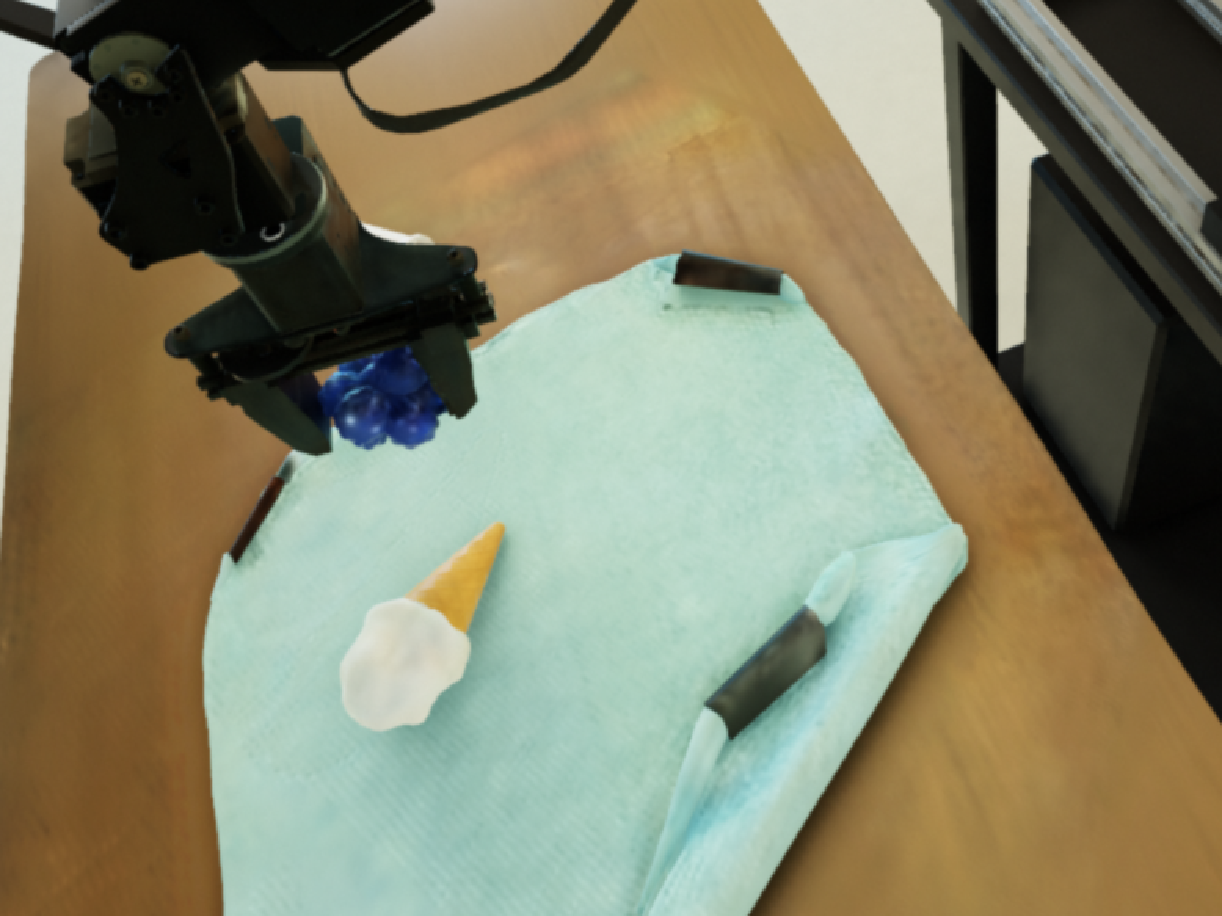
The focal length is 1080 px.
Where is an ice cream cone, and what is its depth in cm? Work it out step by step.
Pixel: (408, 653)
Endpoints: (370, 729), (466, 544)
Size in the image = √((466 − 370)² + (729 − 544)²) = 208 px
True size ≈ 7.8 cm
Depth = focal length × true size ÷ size in the image = 1080 × 7.8 ÷ 208 = 40.5 cm
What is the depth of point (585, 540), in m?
0.432
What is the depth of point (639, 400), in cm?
46.2
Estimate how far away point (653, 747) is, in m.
0.380
